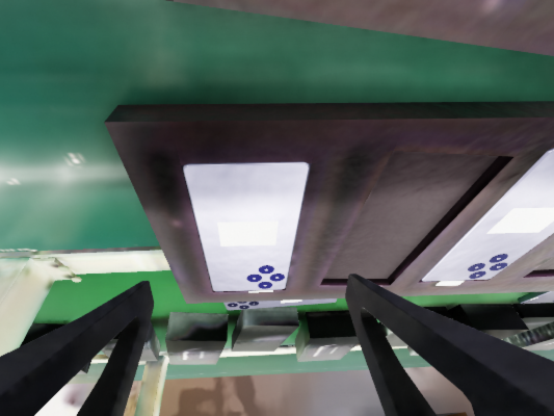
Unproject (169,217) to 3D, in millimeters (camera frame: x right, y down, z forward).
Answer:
(-76, 7, 168)

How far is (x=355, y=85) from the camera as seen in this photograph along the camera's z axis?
140 mm

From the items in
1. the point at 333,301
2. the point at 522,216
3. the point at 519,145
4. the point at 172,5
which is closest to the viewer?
the point at 172,5

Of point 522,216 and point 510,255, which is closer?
point 522,216

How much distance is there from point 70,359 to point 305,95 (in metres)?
0.15

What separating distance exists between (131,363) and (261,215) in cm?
11.0

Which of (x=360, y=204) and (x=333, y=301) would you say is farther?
(x=333, y=301)

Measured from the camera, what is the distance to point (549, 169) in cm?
17.0

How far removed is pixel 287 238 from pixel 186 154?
0.10 metres

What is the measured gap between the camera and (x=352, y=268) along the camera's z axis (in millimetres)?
257

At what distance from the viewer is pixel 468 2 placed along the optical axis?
0.10 meters

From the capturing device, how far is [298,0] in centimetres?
9.2

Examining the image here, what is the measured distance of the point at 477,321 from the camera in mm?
421

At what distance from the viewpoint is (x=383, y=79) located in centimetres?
13.9

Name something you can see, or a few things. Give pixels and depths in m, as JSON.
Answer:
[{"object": "black box", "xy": [339, 335], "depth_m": 0.394}]

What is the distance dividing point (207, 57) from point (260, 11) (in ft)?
0.13

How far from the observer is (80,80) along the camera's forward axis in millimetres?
119

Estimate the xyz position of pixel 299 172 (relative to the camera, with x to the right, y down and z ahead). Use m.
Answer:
(0.013, -0.021, 0.151)
